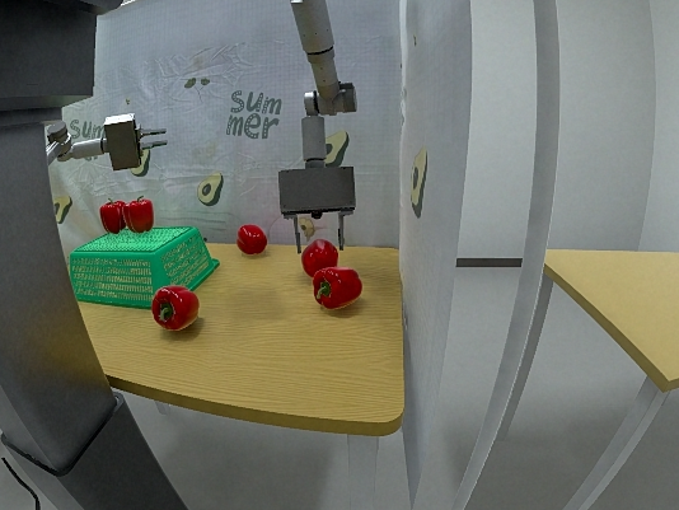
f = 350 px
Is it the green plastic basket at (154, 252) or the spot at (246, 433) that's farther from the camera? The spot at (246, 433) is further away.
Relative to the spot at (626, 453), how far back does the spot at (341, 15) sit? Around 0.316 meters deeper.
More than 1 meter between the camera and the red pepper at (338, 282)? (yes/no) No
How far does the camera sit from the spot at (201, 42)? About 0.793 meters from the camera.
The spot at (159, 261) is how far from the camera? Close to 0.601 meters.
